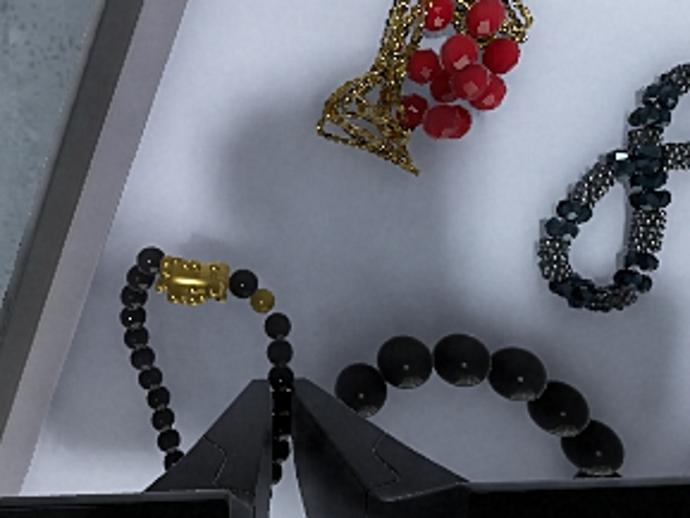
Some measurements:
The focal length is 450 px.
farther object (the small black bead bracelet near (x=182, y=285) | the dark bead bracelet near (x=643, y=146)) - the dark bead bracelet
the dark bead bracelet near (x=643, y=146) to the large black bead bracelet near (x=581, y=440) dist - 0.081 m
closer to viewer the gold chain near (x=464, y=75) vs the large black bead bracelet near (x=581, y=440) - the gold chain
farther item, the spot at (x=624, y=163) vs the spot at (x=17, y=270) - the spot at (x=624, y=163)
depth to the spot at (x=94, y=232) - 0.117 m
depth at the spot at (x=442, y=349) - 0.134 m
